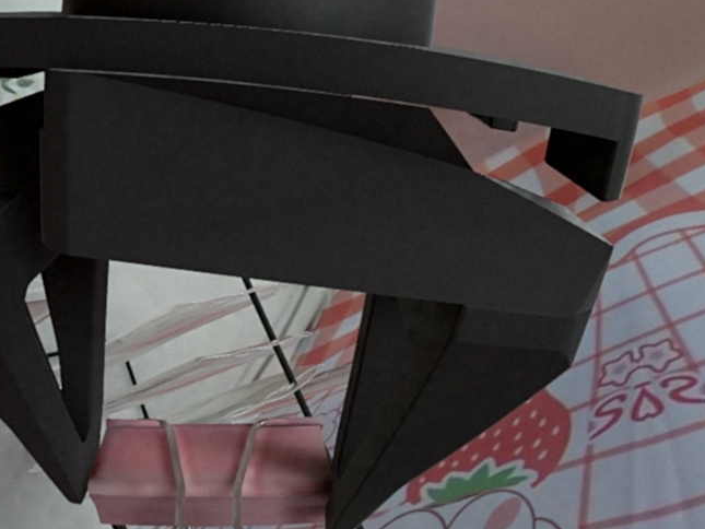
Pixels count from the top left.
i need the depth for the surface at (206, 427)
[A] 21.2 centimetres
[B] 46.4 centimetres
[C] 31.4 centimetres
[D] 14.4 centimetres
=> [D]
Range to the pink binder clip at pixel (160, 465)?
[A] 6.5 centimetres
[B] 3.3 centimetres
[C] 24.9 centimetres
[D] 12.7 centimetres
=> [D]
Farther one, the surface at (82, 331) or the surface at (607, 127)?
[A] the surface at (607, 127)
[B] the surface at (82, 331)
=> [B]
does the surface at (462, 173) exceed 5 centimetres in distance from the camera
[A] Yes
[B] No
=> [A]
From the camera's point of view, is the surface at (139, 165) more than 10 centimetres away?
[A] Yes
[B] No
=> [B]
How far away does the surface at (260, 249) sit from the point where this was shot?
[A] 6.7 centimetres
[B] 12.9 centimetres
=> [A]
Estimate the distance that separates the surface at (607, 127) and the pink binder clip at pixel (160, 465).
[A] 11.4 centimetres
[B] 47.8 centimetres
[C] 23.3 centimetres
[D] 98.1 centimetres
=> [A]
